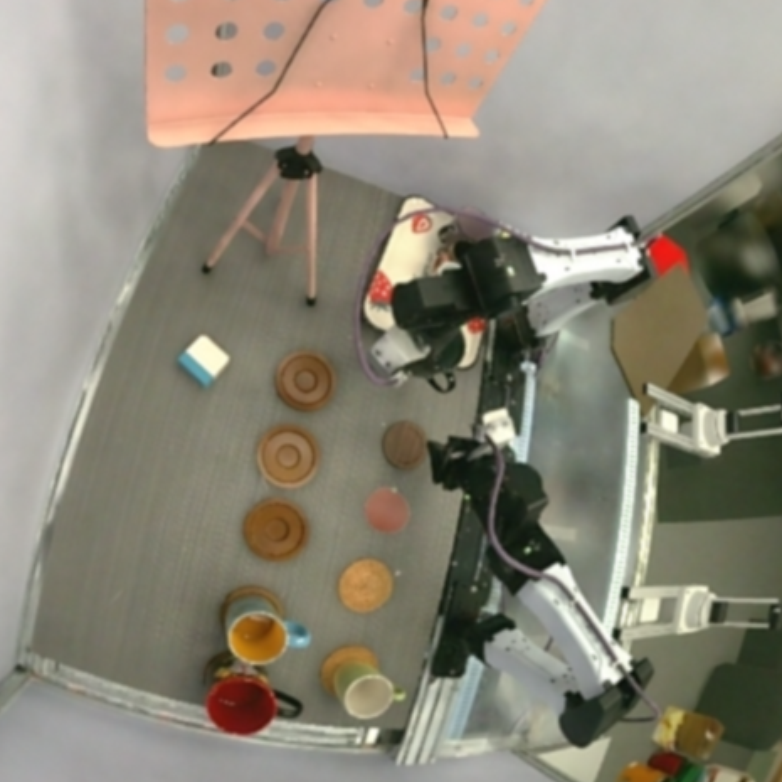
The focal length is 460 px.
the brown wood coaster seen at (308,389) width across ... 109 millimetres.
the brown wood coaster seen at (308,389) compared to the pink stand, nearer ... The pink stand.
